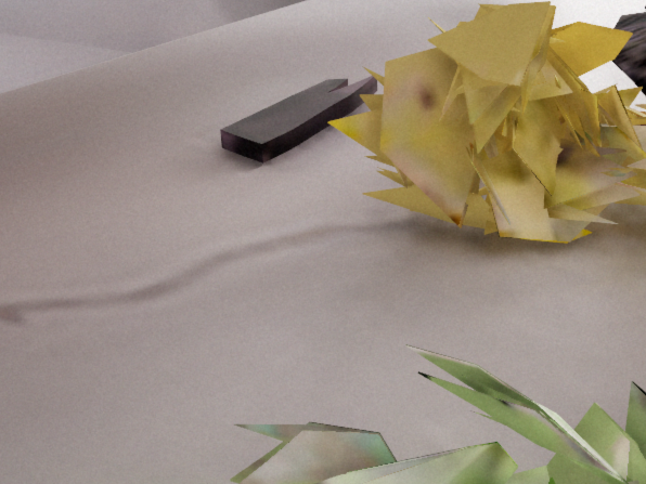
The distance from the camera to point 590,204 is 21.8 in.
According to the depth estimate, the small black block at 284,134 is 26.2 in from the camera.
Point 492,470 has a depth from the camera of 13.3 in.
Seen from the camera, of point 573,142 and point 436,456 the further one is point 573,142.
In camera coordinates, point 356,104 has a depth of 28.1 in.
